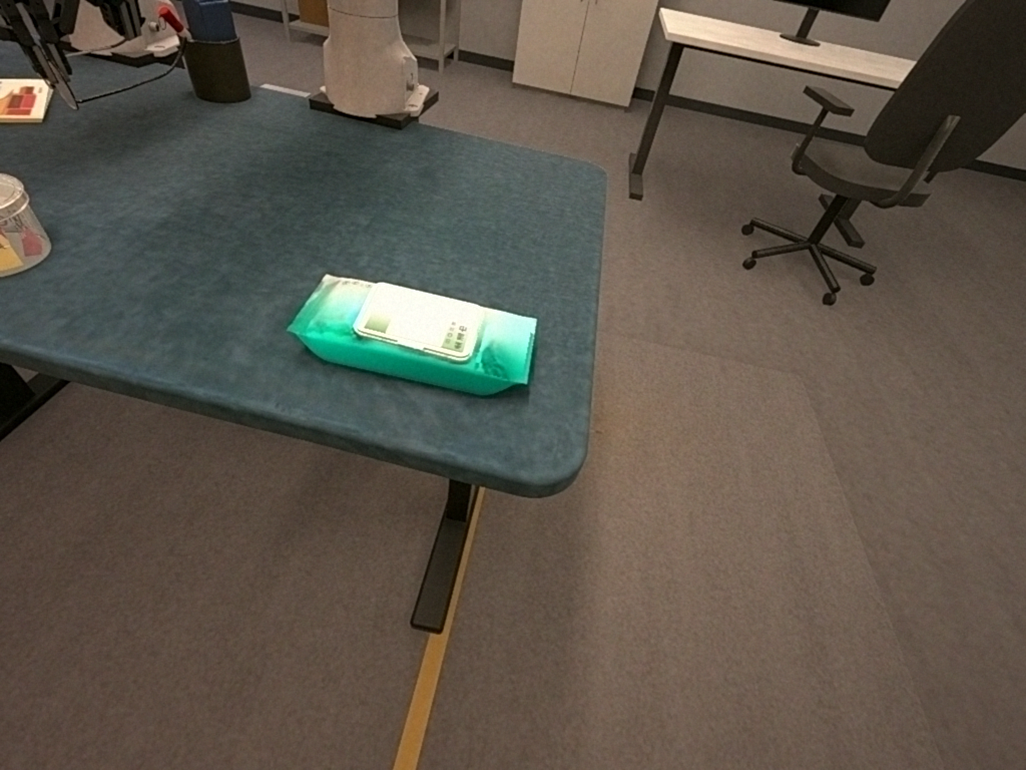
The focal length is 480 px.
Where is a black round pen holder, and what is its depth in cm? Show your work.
Location: (218, 82)
Edges: (189, 75), (245, 64)
Apparent size = √((245 - 189)² + (75 - 64)²) = 57 px
Physical size ≈ 9.0 cm
Depth = focal length × physical size / apparent size = 480 × 9.0 / 57 = 75.8 cm
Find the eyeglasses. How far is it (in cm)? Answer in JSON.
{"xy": [62, 87], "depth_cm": 55.3}
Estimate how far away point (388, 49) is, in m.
0.799
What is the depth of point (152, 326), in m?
0.444
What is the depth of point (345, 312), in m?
0.435
